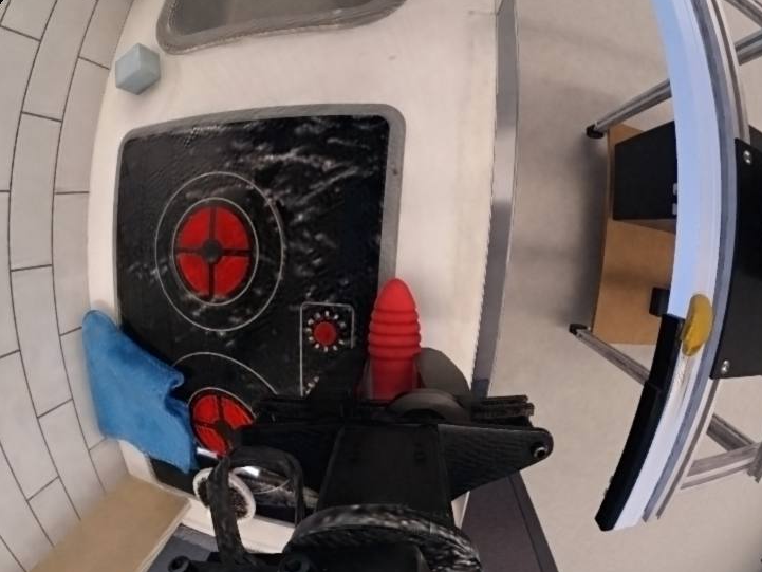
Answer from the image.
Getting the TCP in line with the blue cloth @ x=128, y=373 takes 177 mm left and 19 mm down.
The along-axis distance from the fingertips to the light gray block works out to 12 mm.
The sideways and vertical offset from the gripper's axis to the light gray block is 158 mm left and 174 mm up.
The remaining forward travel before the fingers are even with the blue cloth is 12 mm.
